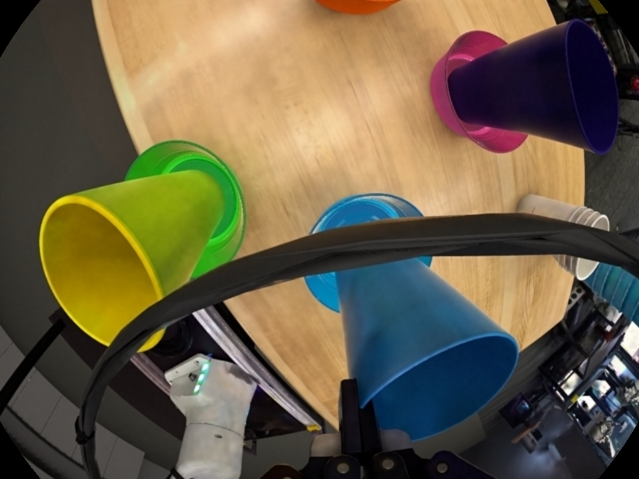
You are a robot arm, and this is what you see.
how far the yellow tumbler at column 111, row 274 from the yellow-green tumbler at column 166, row 236

~3.3 in

The spot at column 84, row 286 vs the spot at column 417, row 132: is the first one nearer the camera?

yes

Is the violet tumbler at column 558, row 101 set back farther from the camera than the yellow tumbler at column 111, row 274?

no

How far away from the viewer does the yellow-green tumbler at column 166, row 236 sit?

~4.1 in

Is the spot at column 309, row 302 further back in the scene than the spot at column 166, row 205?

yes

Depth reading at the spot at column 314, row 468?

~2.5 in

Where along the depth axis is the spot at column 517, row 112, counting from the camera?

~4.8 in

More than 48 in between the camera and the spot at column 168, row 407?

no

